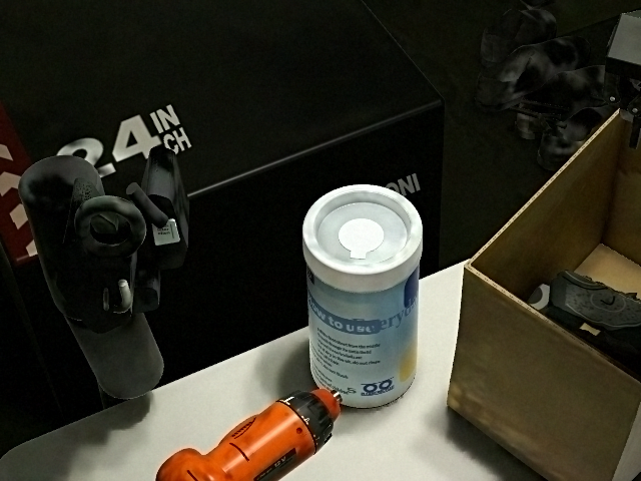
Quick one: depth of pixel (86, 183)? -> The depth is 3.4 ft.
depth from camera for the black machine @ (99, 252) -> About 3.3 ft.
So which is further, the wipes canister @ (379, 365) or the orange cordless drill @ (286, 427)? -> The wipes canister, I'd say.
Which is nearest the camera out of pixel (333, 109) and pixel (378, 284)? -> It looks like pixel (378, 284) is nearer.
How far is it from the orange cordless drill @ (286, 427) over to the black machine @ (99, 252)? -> Around 0.7 ft, point to point.
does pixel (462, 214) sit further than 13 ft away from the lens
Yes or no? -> No.
